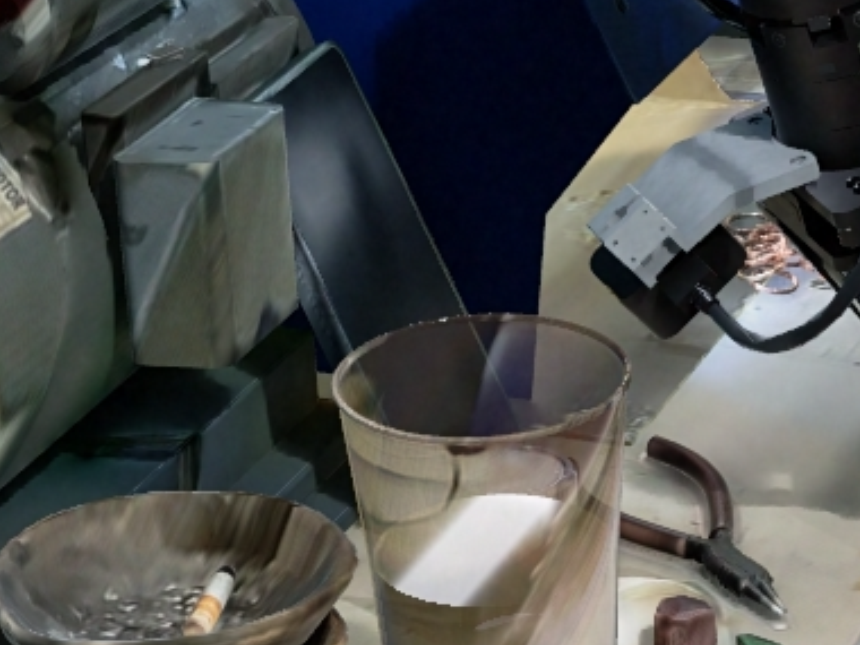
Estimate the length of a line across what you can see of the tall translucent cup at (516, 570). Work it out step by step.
Real size ≈ 7.3 cm
Edges: (368, 570), (617, 570)
Size in pixels = 617 - 368 = 249 px
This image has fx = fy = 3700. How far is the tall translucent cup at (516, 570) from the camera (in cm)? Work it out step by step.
Distance from the camera = focal length * real size / size in pixels = 3700 * 7.3 / 249 = 108.5 cm
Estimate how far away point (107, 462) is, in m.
1.28
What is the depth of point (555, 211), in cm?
159.9
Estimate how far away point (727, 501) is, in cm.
132.4
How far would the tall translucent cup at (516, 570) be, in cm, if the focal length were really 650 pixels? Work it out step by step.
Distance from the camera = focal length * real size / size in pixels = 650 * 7.3 / 249 = 19.1 cm
